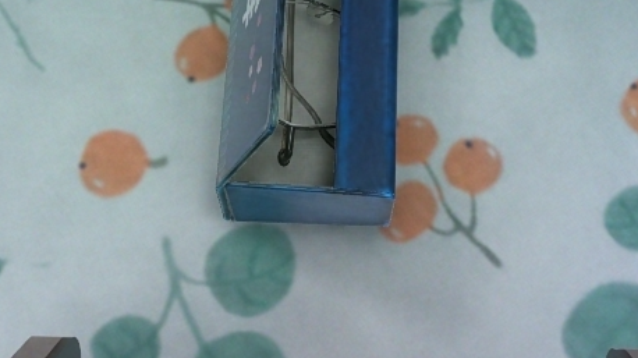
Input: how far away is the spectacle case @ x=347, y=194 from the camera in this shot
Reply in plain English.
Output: 27.1 cm from the camera.
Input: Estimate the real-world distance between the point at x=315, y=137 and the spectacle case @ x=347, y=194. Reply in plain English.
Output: My estimate is 4.7 cm.
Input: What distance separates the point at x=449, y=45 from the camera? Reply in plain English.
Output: Close to 32.5 cm.
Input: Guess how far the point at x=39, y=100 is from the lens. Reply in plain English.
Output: Roughly 32.4 cm from the viewpoint.
